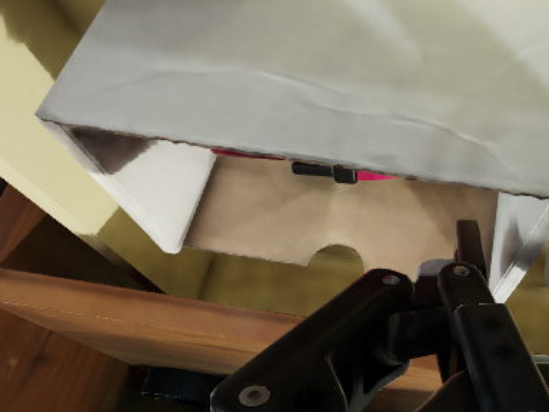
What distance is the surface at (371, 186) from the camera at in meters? about 0.22 m
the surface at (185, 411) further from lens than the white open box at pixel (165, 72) yes
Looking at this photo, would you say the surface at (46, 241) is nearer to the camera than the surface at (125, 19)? no
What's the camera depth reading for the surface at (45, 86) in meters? about 0.24 m
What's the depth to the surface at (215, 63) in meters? about 0.15 m
